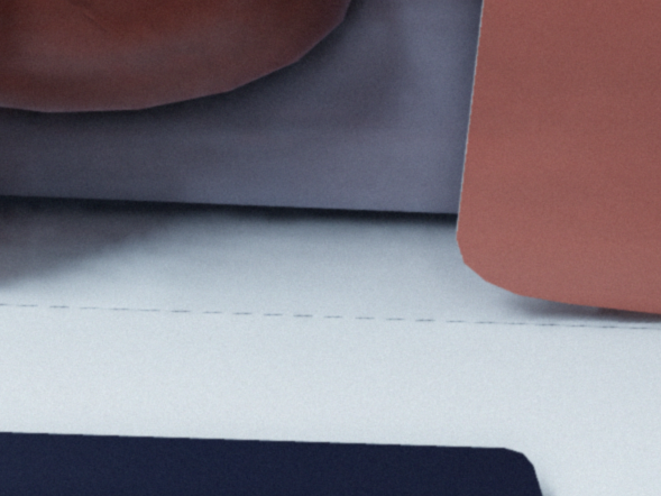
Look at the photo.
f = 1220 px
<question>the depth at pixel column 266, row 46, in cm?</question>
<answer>around 12.5cm</answer>
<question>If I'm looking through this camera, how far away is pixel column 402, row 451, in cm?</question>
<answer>around 10.0cm</answer>
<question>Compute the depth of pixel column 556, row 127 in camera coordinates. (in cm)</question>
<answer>around 11.8cm</answer>
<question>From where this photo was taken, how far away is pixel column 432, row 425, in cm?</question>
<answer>around 10.9cm</answer>
